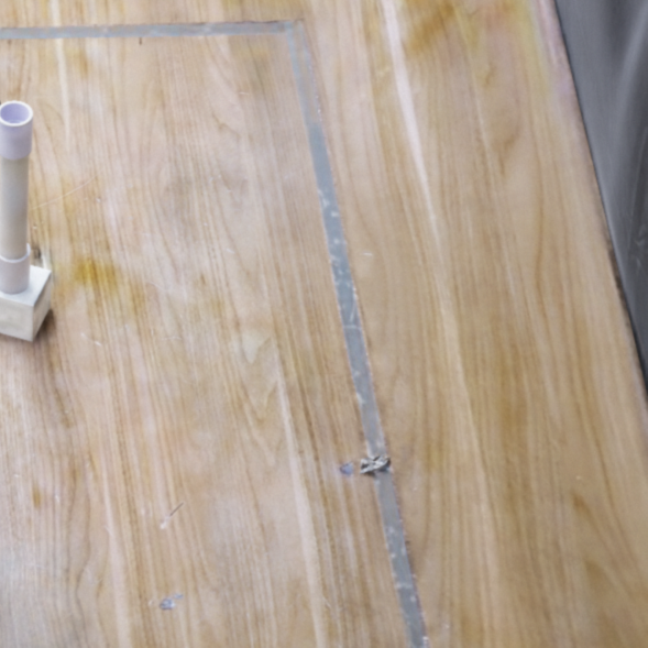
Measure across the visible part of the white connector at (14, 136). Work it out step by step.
True size ≈ 5.4 cm
Edge pixels: (14, 101), (14, 160)
Apparent size = 160 - 101 = 59 px
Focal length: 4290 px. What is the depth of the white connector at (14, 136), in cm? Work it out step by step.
Depth = focal length × true size / apparent size = 4290 × 5.4 / 59 = 392.6 cm
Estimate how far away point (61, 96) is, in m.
4.306
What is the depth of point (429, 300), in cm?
411.5
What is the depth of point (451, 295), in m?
4.121
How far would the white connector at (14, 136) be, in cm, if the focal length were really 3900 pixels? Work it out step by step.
Depth = focal length × true size / apparent size = 3900 × 5.4 / 59 = 356.9 cm
